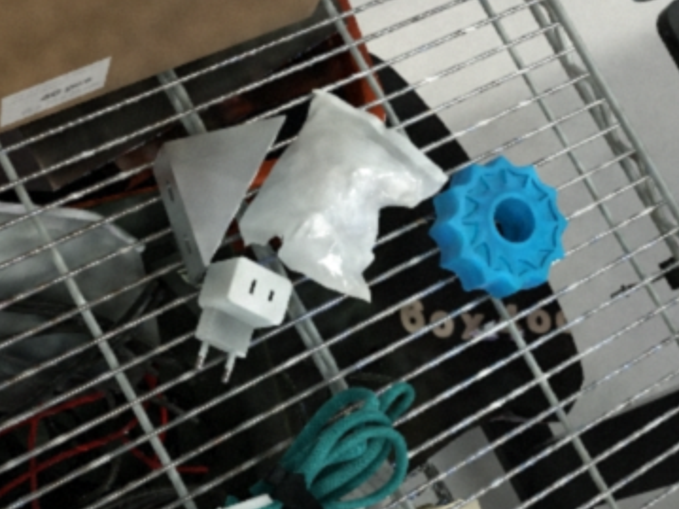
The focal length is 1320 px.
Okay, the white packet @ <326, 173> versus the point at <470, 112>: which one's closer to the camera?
the white packet @ <326, 173>
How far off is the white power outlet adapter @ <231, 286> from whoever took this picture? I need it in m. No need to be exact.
approx. 0.72 m
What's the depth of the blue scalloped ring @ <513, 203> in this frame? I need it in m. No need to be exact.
approx. 0.80 m
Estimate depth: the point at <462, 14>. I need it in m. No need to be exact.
approx. 1.71 m
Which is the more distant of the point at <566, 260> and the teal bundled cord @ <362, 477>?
the point at <566, 260>
